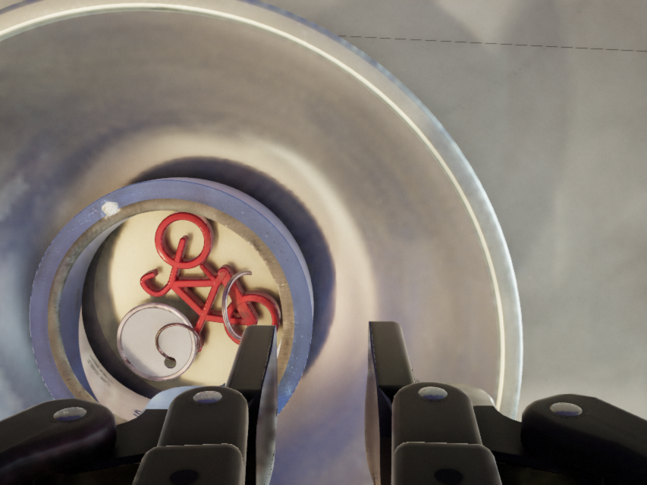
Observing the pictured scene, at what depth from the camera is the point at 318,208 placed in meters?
0.262

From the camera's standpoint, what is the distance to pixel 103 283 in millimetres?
271

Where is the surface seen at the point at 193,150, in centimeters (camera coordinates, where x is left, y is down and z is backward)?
(4.5, -3.2, -25.9)

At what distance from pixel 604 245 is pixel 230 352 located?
0.143 metres

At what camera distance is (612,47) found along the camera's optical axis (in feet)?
0.843

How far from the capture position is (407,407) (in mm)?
105

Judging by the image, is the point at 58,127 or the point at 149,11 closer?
the point at 149,11

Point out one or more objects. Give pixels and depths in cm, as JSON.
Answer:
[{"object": "white key tag", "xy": [146, 347], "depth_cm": 27.0}, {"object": "keychain", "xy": [218, 279], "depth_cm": 26.5}]

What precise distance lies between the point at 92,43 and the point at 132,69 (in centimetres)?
1.8

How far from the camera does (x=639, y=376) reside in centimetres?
27.8

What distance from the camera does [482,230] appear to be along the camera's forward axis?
191mm

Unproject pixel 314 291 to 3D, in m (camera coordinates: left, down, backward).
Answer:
(0.003, 0.018, -0.271)

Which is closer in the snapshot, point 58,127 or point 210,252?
point 58,127

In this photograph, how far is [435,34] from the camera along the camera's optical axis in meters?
0.257

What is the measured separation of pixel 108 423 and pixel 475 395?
0.058m

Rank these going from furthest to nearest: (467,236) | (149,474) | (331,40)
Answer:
1. (467,236)
2. (331,40)
3. (149,474)

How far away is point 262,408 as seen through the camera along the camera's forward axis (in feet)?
0.399

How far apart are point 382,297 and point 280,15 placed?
4.44 inches
